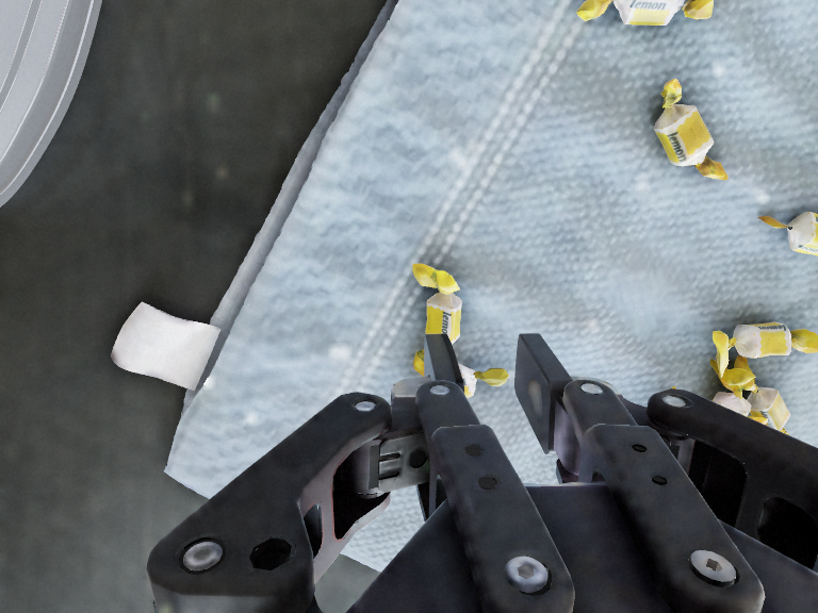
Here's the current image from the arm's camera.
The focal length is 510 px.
From the tips of the fingers, how far forward along the approach axis is the sweet at [748, 341] in centimeters? No need to be exact. Number only.
5
Which horizontal and vertical shift centers the end effector on the point at [316, 297] in centimeters? No need to be exact.
left by 6, up by 0
How far must I push the gripper forward so the fingertips line up with the point at [316, 297] in centimeters? No need to be exact. Number only.
6
